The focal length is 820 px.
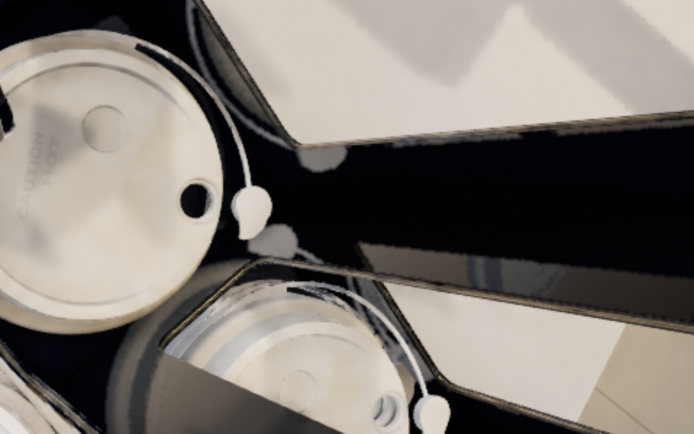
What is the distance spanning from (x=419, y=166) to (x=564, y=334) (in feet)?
0.589

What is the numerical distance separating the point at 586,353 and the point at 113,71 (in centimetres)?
23.3

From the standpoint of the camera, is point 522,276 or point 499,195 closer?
point 522,276

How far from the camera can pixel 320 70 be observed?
35.2cm

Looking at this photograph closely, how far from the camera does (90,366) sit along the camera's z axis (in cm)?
24.7

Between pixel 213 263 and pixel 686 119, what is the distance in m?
0.164

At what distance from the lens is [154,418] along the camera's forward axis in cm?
19.5

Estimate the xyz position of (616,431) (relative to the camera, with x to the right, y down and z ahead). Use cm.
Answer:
(41.1, 32.7, 126.4)

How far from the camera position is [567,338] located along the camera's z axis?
14.11 inches

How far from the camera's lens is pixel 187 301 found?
24.9 centimetres

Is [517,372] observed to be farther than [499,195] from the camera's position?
Yes

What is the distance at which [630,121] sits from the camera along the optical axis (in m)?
0.149

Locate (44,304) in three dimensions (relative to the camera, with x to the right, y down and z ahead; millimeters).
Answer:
(-84, 24, 227)

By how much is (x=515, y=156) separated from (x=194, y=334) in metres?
0.127

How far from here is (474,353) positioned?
34.2 centimetres

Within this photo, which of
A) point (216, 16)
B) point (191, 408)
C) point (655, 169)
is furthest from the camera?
point (216, 16)

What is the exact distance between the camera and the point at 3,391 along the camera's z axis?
0.266 metres

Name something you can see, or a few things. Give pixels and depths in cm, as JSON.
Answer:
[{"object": "white lids", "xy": [316, 376], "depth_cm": 26.2}]
